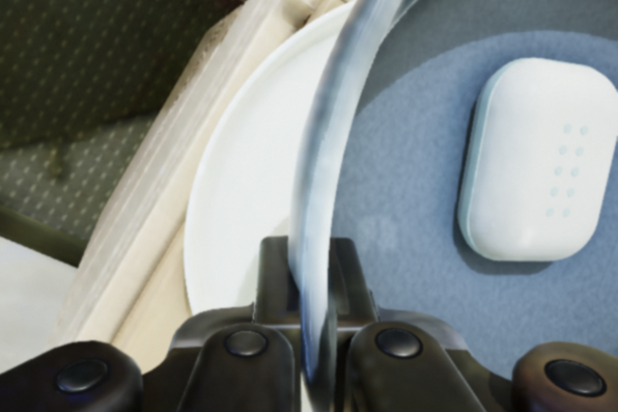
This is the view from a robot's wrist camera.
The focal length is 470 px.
the white rounded box seen at (518, 195) offset from gripper (L/R) (metres; positive means right) = +0.06
TCP advance needed to reach the white rounded box seen at (518, 195) (metres) = 0.03
up-down alignment to the white rounded box seen at (518, 195), tool frame (metres; count down as positive) = -0.01
